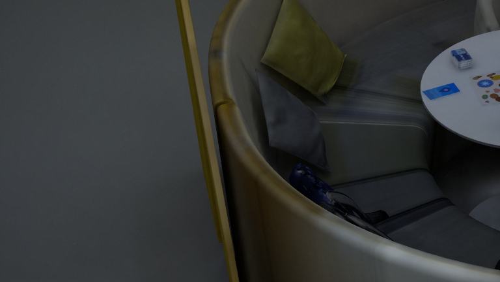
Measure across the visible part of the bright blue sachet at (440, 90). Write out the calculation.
Real size ~ 11.9 cm
Edges: (426, 95), (456, 86)
Size in the image = sqrt((456 - 426)**2 + (95 - 86)**2) = 31 px
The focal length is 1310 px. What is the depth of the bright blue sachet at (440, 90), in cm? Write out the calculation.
Depth = focal length * real size / size in the image = 1310 * 11.9 / 31 = 502.9 cm
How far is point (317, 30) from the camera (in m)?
5.274
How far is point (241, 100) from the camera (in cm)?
463.0
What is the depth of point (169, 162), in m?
5.751
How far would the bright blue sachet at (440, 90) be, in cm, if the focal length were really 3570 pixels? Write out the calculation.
Depth = focal length * real size / size in the image = 3570 * 11.9 / 31 = 1370.4 cm
